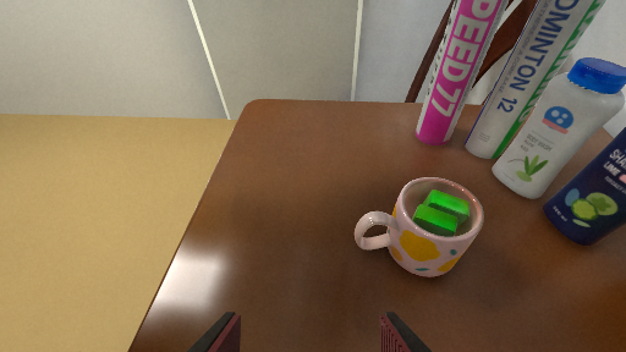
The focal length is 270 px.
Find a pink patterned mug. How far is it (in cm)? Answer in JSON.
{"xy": [428, 262], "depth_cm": 32.7}
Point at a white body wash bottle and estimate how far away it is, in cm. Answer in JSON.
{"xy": [554, 126], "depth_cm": 36.9}
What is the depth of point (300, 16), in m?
1.372
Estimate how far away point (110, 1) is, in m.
1.408
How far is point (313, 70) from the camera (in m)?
1.578
